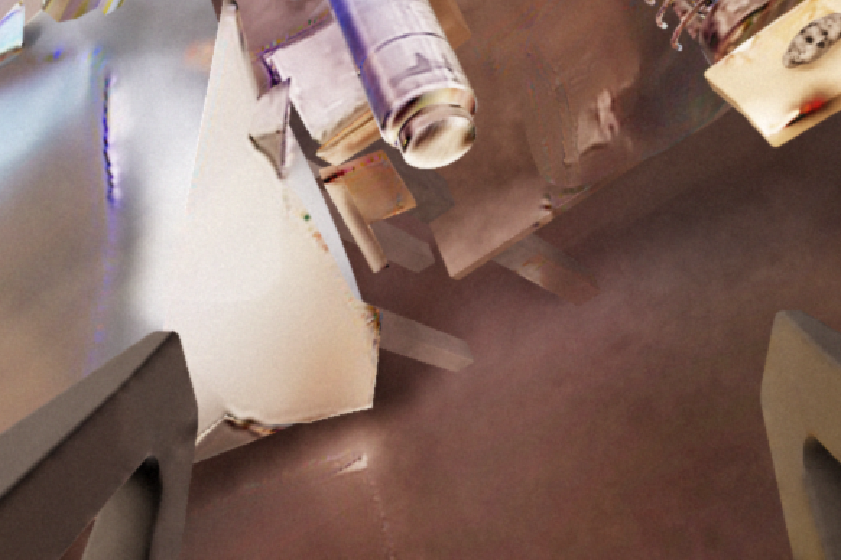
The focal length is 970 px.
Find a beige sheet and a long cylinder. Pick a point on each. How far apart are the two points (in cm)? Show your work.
Beige sheet: pixel (327, 329), depth ~ 117.0 cm
Long cylinder: pixel (400, 38), depth ~ 38.6 cm
Offset across the image ~ 22.6 cm
Depth offset = 117.0 - 38.6 = 78.4 cm
Straight-line distance = sqrt(offset across the image**2 + depth offset**2) = sqrt(22.6**2 + 78.4**2) = 81.6 cm
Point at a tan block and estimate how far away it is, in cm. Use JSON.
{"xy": [752, 85], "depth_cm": 37.1}
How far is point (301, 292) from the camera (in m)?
1.082
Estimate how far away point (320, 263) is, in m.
1.046
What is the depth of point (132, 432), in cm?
9.7
